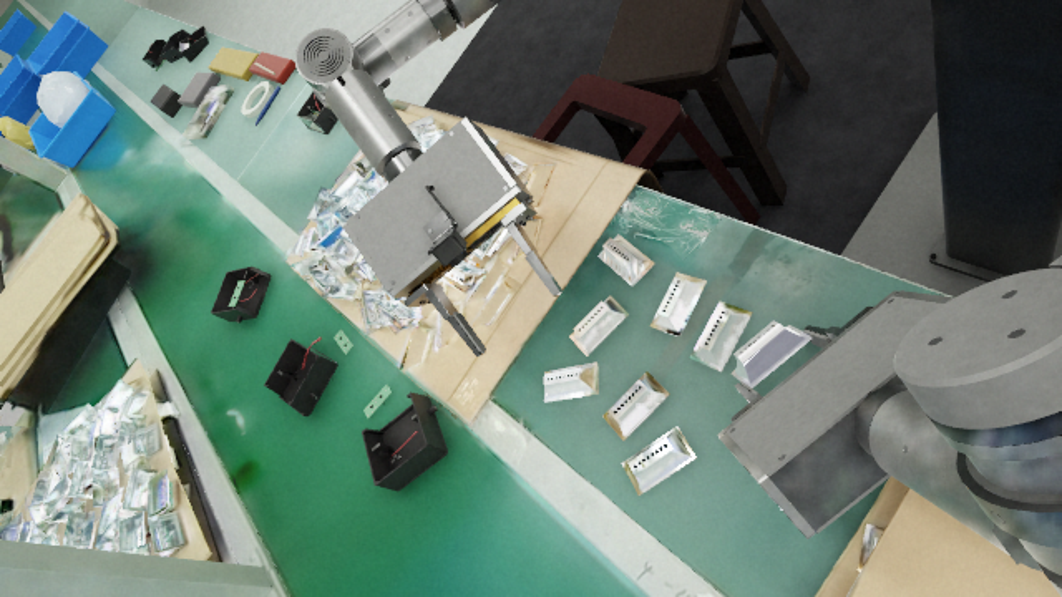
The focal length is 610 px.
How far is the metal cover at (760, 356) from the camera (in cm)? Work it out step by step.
Actual span ~ 6.2 cm
Edge pixels: (735, 377), (794, 328)
Span in the image = sqrt((794 - 735)**2 + (377 - 328)**2) = 77 px
Depth = focal length * actual span / span in the image = 610 * 6.2 / 77 = 49.1 cm
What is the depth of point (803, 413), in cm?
35.7
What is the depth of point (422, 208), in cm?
53.8
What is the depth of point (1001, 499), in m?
0.18
